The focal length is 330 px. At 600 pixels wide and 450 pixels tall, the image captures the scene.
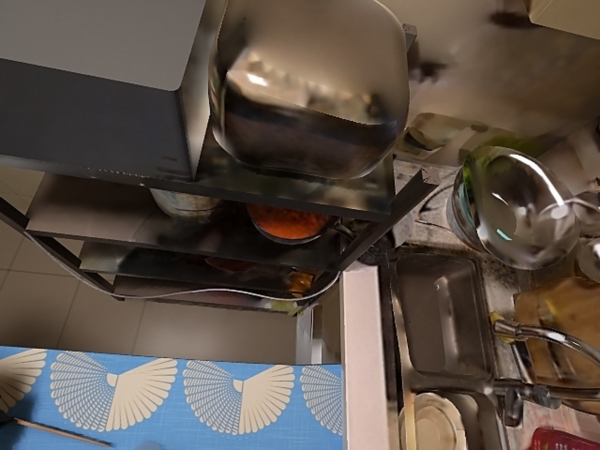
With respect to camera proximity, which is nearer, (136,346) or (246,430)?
(246,430)

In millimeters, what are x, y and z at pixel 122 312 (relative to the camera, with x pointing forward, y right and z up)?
(1487, -806, -398)

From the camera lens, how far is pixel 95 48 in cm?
36.1

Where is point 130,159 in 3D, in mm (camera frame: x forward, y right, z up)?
(478, -247, 95)

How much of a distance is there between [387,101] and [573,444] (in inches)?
34.19

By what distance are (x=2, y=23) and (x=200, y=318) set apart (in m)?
1.37

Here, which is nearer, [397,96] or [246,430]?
[397,96]

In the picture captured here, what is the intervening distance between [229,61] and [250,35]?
46 mm

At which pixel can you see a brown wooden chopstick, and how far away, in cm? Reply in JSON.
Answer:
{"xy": [50, 430], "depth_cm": 65.7}

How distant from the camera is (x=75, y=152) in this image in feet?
1.54

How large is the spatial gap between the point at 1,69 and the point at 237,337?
1.38 m

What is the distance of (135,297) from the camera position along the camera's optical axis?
0.92 m

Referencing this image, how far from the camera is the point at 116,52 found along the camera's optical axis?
36.5 cm

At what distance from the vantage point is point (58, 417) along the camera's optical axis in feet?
2.28

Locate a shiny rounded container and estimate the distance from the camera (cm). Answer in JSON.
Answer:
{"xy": [327, 78], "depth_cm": 40.2}

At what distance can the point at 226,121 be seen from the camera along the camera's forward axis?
44.6 centimetres

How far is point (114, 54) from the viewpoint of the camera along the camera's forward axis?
363mm

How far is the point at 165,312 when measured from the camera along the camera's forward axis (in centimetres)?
152.3
